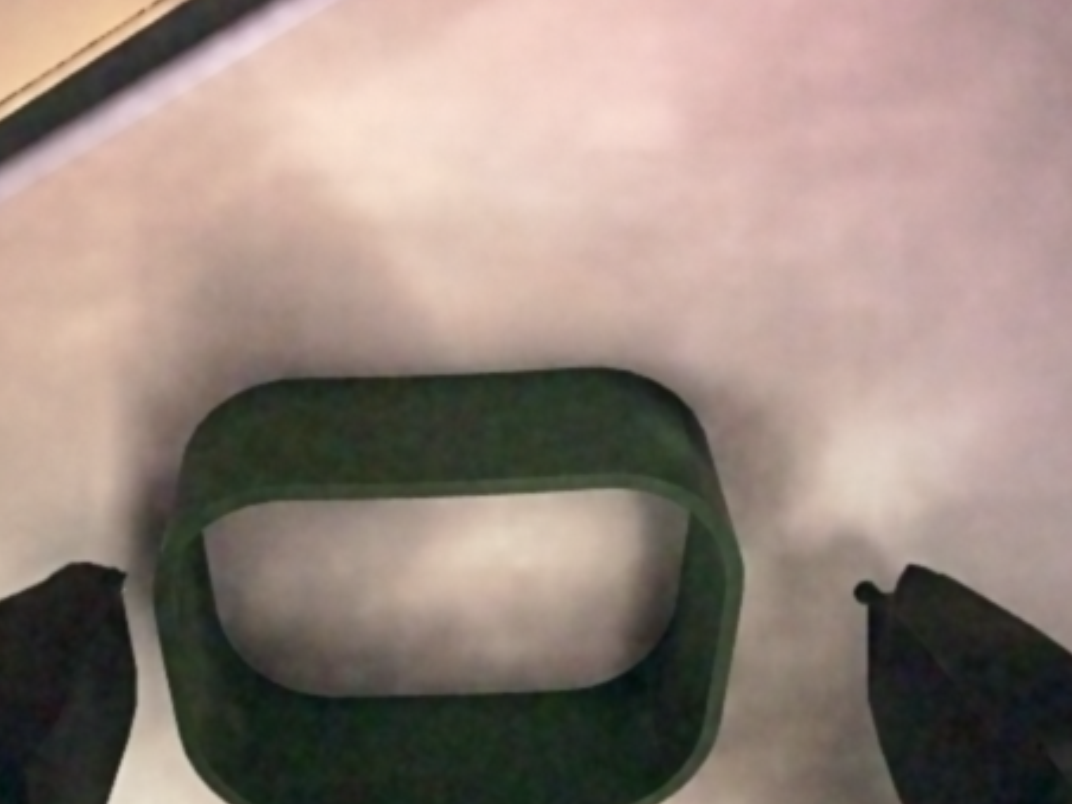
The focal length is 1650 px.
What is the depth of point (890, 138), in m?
0.13
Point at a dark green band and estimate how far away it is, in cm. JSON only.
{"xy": [461, 762], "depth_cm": 15.0}
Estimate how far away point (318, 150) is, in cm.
13.0
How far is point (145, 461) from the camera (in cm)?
14.5
